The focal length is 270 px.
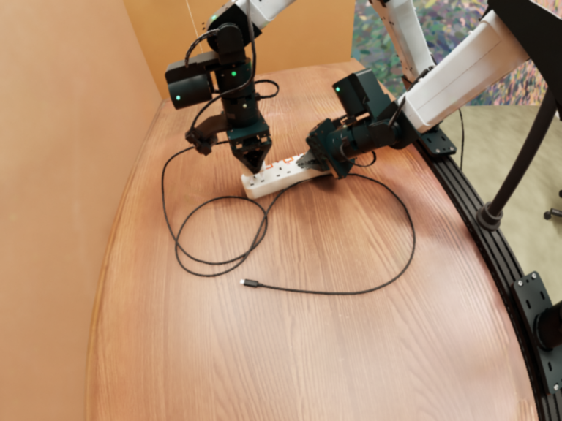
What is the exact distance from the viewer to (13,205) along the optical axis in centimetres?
27.5

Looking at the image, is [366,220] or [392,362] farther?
[366,220]

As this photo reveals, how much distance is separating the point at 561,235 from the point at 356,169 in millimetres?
1682

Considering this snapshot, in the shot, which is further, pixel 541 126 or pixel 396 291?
pixel 396 291

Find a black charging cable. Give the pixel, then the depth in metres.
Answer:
[178,153], 0.467 metres

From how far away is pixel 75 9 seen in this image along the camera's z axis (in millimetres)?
395

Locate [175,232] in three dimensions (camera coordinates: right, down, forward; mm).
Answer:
(-216, 45, 517)

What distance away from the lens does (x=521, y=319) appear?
284 millimetres

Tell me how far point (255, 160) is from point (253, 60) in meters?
0.21

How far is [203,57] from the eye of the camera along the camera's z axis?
330 mm

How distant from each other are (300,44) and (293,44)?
2.5 centimetres

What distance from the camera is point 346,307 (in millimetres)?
378

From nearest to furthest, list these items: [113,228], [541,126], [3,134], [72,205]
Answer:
1. [541,126]
2. [3,134]
3. [72,205]
4. [113,228]

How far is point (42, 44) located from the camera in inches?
12.35

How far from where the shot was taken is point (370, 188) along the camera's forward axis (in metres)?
0.51

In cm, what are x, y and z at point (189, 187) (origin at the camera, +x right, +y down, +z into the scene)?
(-21.3, -5.3, 59.5)

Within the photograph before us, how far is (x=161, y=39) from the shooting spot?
30.47 inches

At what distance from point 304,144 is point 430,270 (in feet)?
1.32
